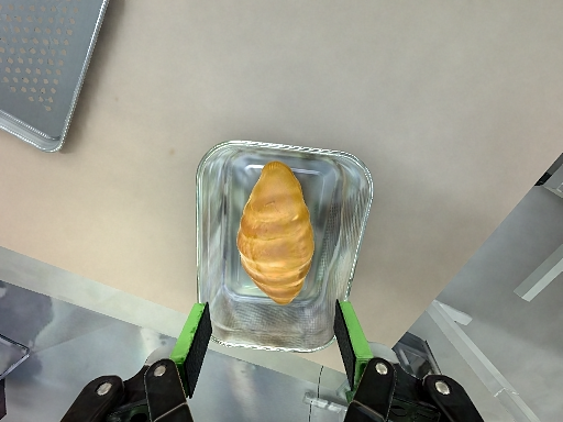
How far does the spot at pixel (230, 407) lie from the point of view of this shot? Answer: 1638 millimetres.
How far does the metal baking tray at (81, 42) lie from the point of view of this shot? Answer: 190 millimetres.
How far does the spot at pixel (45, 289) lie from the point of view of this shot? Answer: 1293 millimetres.
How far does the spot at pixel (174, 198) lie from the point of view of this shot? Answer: 236 millimetres.
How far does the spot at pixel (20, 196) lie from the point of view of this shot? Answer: 235 millimetres.
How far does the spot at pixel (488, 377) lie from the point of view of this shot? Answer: 889 millimetres.
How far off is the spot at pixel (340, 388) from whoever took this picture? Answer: 1553 millimetres.
